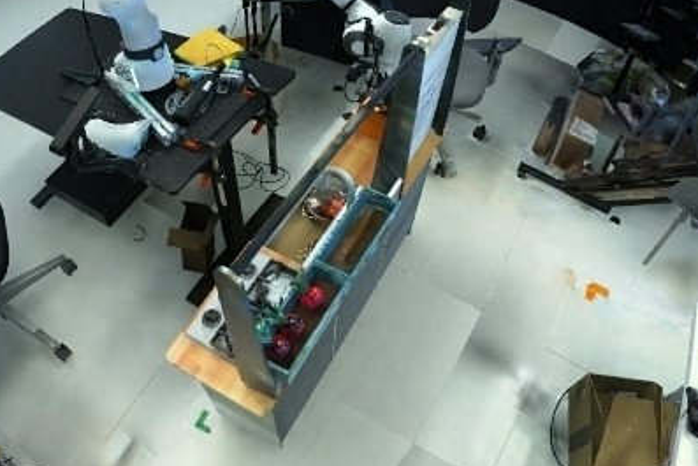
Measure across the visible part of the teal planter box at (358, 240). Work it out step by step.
Physical size ≈ 11.1 cm
Opposite edges: (335, 225), (374, 251)
Size in pixels = √((374 - 335)² + (251 - 225)²) = 47 px
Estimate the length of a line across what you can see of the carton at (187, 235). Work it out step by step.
Physical size ≈ 18.0 cm
Opposite edges: (168, 232), (214, 240)
Size in pixels = √((214 - 168)² + (240 - 232)²) = 47 px
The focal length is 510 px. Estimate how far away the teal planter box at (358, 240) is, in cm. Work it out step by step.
Distance from the camera = focal length · physical size / size in pixels = 510 · 11.1 / 47 = 120.4 cm
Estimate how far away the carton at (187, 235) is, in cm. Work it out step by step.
Distance from the camera = focal length · physical size / size in pixels = 510 · 18.0 / 47 = 195.3 cm
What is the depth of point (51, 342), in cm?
166.7
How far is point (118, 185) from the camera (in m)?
1.972
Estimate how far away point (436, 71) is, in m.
1.281
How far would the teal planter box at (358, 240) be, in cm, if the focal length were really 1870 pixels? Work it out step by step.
Distance from the camera = focal length · physical size / size in pixels = 1870 · 11.1 / 47 = 441.6 cm
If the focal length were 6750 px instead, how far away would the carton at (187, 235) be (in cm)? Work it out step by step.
Distance from the camera = focal length · physical size / size in pixels = 6750 · 18.0 / 47 = 2585.1 cm
